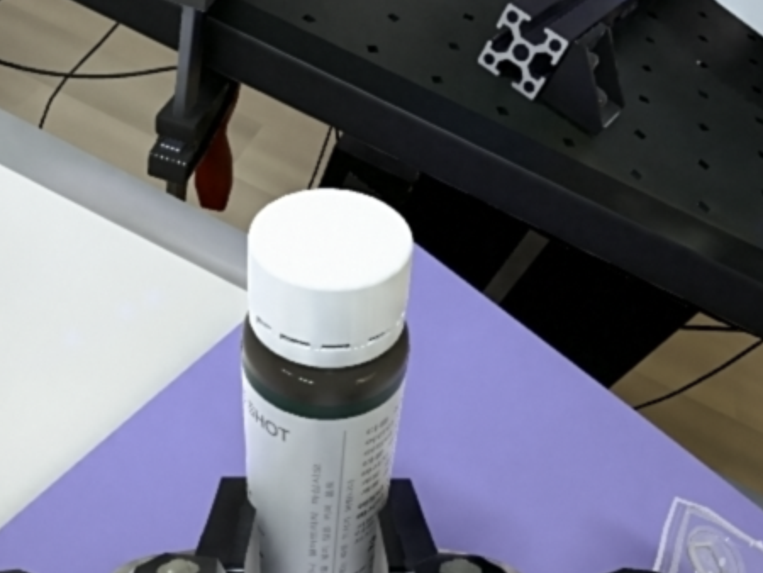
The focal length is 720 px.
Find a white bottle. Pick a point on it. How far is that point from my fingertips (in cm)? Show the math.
Where the fingertips would meet: at (315, 532), depth ≈ 13.1 cm
White bottle: at (311, 487), depth ≈ 10.2 cm
Ahead = object depth − fingertip depth = 10.2 − 13.1 = -2.9 cm
Right of the fingertips ≈ -0.1 cm
Down from the fingertips ≈ -1.9 cm
Straight-line distance = √(ahead² + right² + down²) = √((-2.9)² + (-0.1)² + (-1.9)²) = 3.5 cm
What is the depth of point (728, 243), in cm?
28.7
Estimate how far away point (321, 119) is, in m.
0.32
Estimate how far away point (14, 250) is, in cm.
25.8
